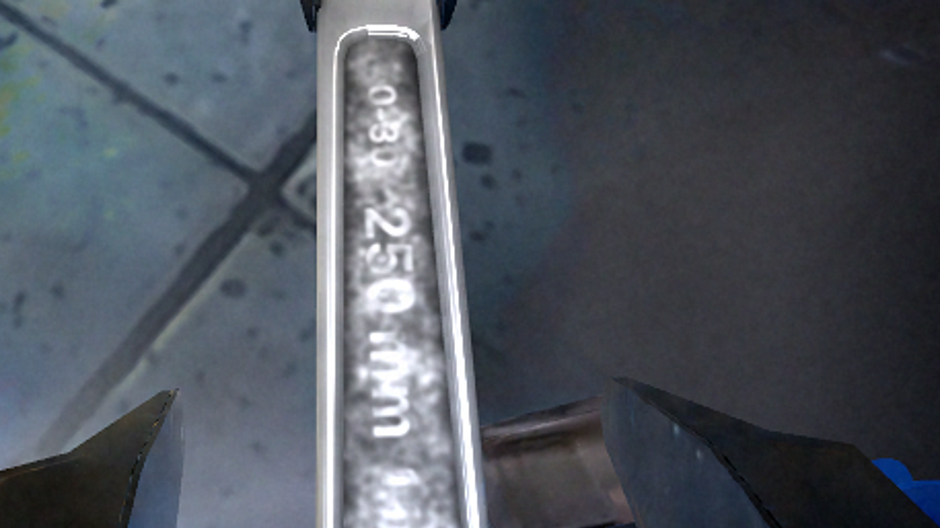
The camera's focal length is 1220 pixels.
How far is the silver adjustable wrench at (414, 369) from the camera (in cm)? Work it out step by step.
True size ≈ 2.3 cm
Endpoints: (317, 369), (473, 369)
Size in pixels = 473 - 317 = 156 px
Depth = focal length * true size / size in pixels = 1220 * 2.3 / 156 = 18.0 cm
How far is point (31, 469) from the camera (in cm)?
9.9
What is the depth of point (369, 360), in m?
0.178
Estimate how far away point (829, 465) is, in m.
0.097
